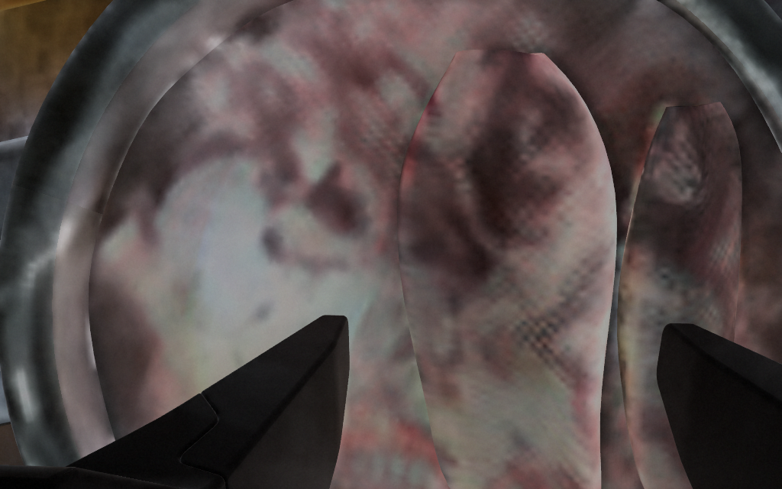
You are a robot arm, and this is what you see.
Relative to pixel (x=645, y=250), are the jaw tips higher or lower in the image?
The jaw tips are lower in the image.

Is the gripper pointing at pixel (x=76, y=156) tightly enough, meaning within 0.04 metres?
No.

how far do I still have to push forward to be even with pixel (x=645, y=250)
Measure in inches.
Pixel (x=645, y=250): 0.9 inches.

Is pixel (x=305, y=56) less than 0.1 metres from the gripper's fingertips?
Yes.

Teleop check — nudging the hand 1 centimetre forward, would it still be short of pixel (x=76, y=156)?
Yes.

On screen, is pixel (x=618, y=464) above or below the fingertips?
In the image, pixel (x=618, y=464) is below the fingertips.

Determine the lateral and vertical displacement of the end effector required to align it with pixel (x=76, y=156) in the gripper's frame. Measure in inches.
Go 3.1 inches to the left and 1.0 inches up.

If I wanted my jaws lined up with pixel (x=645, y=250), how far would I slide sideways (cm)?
Roughly 2.8 centimetres to the right.

